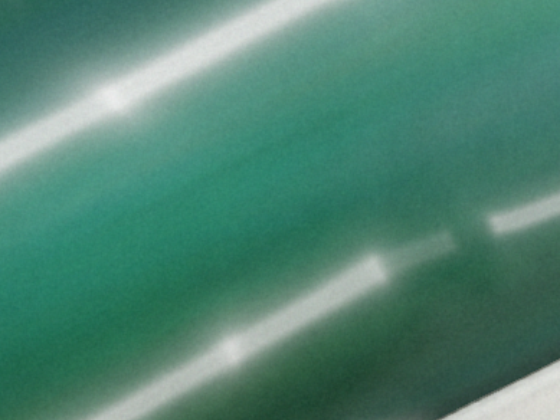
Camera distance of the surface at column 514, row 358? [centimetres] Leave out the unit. 20.4
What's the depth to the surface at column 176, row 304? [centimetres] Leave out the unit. 23.2
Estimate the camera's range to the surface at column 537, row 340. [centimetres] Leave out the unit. 20.1
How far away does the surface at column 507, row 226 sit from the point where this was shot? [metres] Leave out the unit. 0.199
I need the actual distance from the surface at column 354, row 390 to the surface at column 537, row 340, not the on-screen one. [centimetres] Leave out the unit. 7.4
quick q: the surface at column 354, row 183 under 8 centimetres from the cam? No
